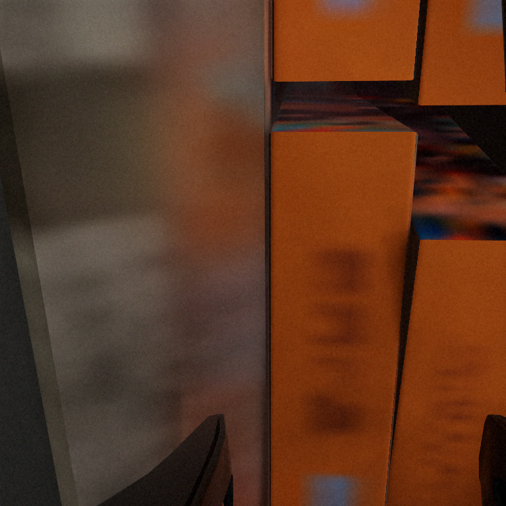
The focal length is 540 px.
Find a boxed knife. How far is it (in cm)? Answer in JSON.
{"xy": [333, 450], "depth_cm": 12.8}
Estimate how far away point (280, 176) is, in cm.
10.8
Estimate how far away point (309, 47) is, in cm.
11.2
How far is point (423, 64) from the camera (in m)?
0.111
